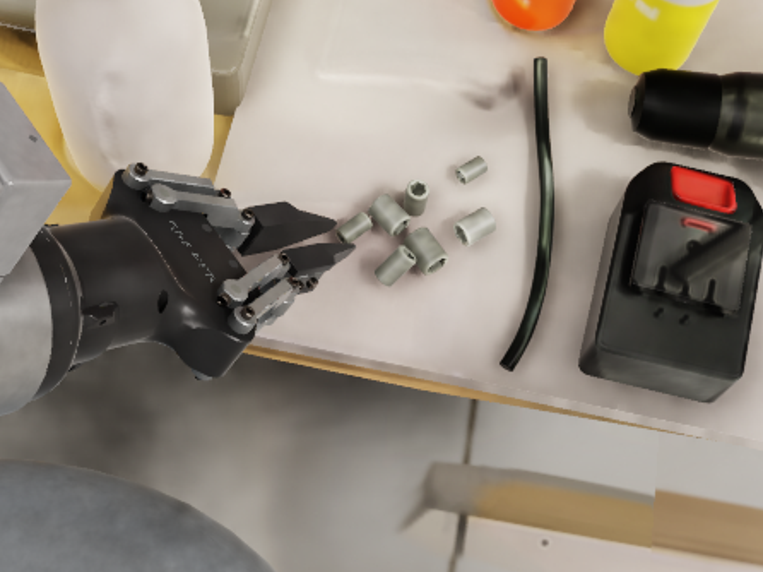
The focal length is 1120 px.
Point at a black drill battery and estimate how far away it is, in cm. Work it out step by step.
Location: (685, 245)
Edges: (655, 391), (703, 169)
Span in pixels = √((703 - 655)² + (391 - 169)²) = 227 px
Real span ≈ 11.3 cm
Depth = focal length · real span / span in pixels = 1120 · 11.3 / 227 = 55.8 cm
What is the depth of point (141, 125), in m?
0.49
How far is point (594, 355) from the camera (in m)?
0.52
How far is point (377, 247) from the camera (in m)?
0.56
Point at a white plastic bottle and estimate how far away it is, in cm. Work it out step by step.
Location: (139, 59)
Edges: (46, 78), (208, 52)
Span in pixels = √((208 - 46)² + (78 - 52)²) = 164 px
Real span ≈ 7.0 cm
Depth = focal length · real span / span in pixels = 1120 · 7.0 / 164 = 47.8 cm
